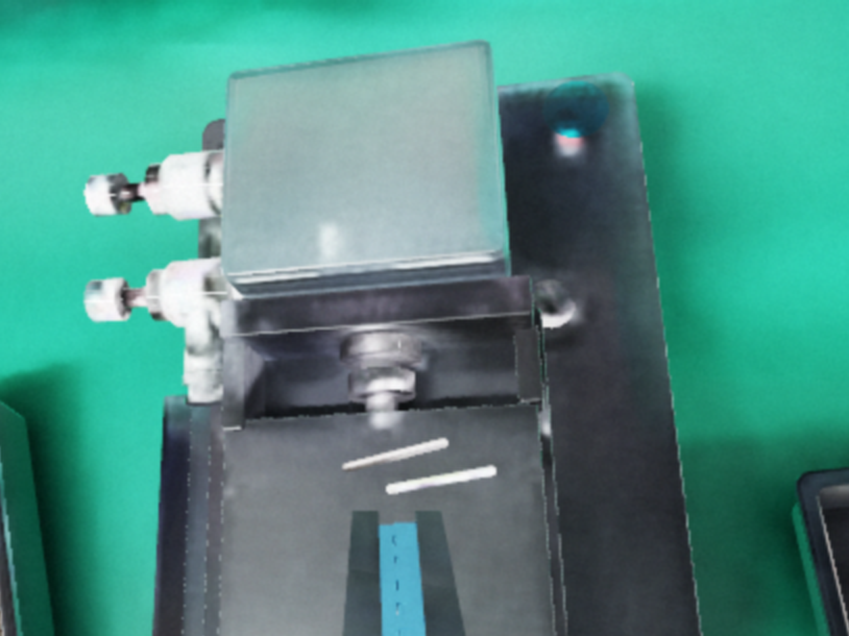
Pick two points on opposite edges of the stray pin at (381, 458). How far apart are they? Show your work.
Actual size: about 2.5 cm
Endpoints: (342, 469), (446, 442)
Size in the image = sqrt((446 - 342)^2 + (469 - 442)^2) = 107 px
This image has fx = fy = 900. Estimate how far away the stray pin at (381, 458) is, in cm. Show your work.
Depth = focal length * actual size / size in the image = 900 * 2.5 / 107 = 21.0 cm
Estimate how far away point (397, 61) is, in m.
0.214
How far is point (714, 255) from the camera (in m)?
0.336
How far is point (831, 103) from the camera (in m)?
0.345
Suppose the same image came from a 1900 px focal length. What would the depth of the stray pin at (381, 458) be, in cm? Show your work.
Depth = focal length * actual size / size in the image = 1900 * 2.5 / 107 = 44.4 cm
